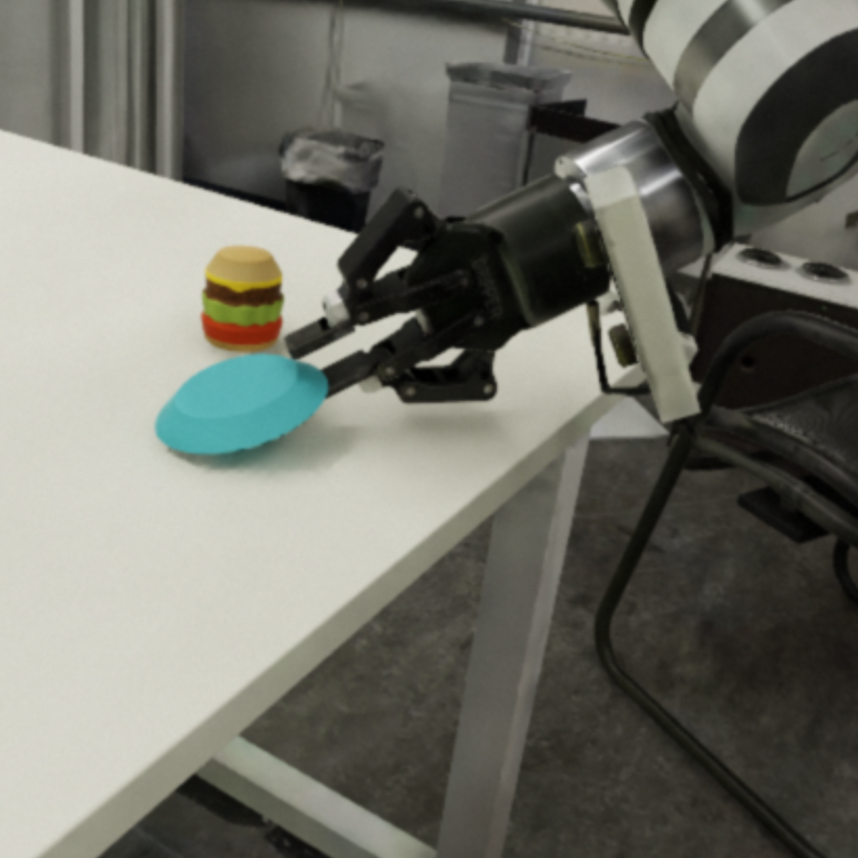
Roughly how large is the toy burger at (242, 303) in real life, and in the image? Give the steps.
True size ≈ 6.9 cm
Edges: (242, 244), (242, 352)
Size in the image = 352 - 244 = 108 px
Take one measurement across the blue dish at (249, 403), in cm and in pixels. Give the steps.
True size ≈ 9.6 cm
Edges: (154, 425), (327, 381)
Size in the image = √((327 - 154)² + (425 - 381)²) = 179 px
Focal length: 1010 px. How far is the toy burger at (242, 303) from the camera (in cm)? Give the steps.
Distance = focal length × true size / size in the image = 1010 × 6.9 / 108 = 64.5 cm
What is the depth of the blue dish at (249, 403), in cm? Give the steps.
Distance = focal length × true size / size in the image = 1010 × 9.6 / 179 = 54.2 cm
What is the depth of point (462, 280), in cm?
54.4
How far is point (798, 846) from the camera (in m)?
1.343
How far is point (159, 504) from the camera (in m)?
0.481
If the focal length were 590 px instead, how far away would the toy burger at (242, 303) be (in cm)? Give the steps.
Distance = focal length × true size / size in the image = 590 × 6.9 / 108 = 37.7 cm
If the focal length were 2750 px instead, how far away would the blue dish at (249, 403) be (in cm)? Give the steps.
Distance = focal length × true size / size in the image = 2750 × 9.6 / 179 = 147.5 cm
